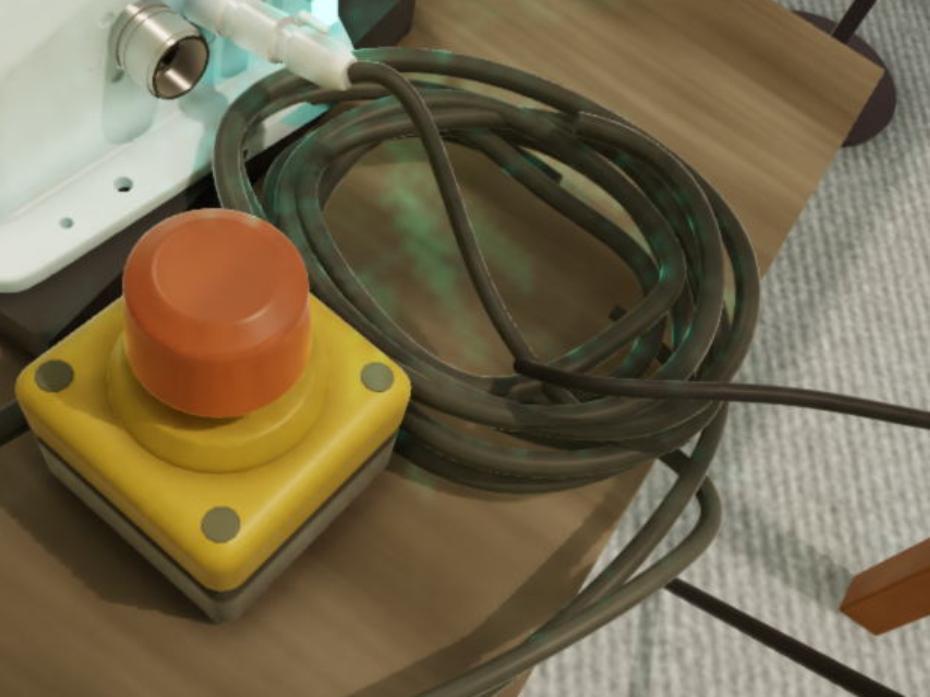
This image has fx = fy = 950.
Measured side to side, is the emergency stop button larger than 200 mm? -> no
